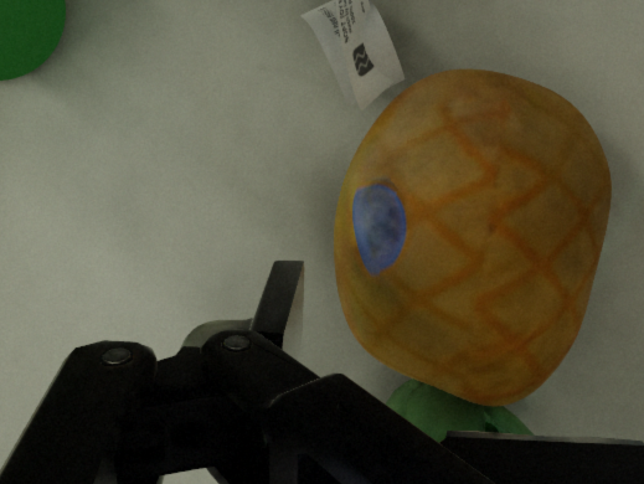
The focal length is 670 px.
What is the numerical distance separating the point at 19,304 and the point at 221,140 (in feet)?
0.315

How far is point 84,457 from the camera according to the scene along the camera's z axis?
0.086m

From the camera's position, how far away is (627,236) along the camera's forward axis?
24.3cm

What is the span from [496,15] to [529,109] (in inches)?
3.48

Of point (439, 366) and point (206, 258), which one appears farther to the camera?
point (206, 258)

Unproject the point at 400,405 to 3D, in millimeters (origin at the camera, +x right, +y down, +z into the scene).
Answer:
(26, 54, 219)

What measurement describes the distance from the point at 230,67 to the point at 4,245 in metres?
0.105

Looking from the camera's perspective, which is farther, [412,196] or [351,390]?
[412,196]

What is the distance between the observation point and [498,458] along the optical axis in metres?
0.092

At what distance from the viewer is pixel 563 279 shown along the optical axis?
0.173 meters

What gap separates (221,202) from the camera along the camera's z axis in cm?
25.0

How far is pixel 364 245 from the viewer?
0.183 metres

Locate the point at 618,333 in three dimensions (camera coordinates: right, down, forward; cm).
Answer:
(11.2, 3.4, 24.4)

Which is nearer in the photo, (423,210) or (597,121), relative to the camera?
(423,210)

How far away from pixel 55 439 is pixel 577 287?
0.139 meters

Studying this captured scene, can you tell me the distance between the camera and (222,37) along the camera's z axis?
0.249 metres

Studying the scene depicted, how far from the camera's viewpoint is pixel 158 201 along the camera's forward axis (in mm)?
252
